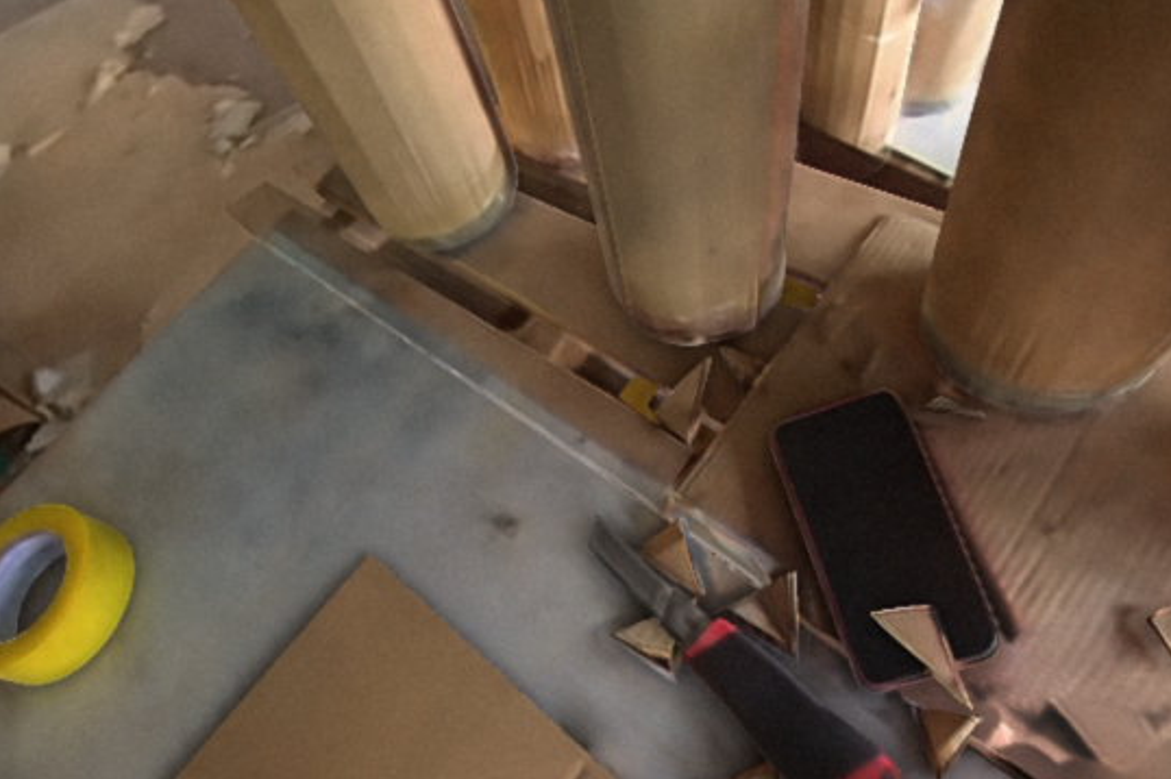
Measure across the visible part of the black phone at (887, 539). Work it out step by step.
Real size ≈ 7.6 cm
Endpoints: (814, 566), (948, 517)
Size in the image = √((948 − 814)² + (566 − 517)²) = 143 px
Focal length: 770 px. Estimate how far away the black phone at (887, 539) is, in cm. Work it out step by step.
Distance from the camera = focal length × real size / size in the image = 770 × 7.6 / 143 = 40.9 cm
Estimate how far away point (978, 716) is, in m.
0.38
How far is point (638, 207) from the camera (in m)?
0.42
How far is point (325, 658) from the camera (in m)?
0.50
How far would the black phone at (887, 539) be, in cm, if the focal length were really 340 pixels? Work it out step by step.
Distance from the camera = focal length × real size / size in the image = 340 × 7.6 / 143 = 18.1 cm
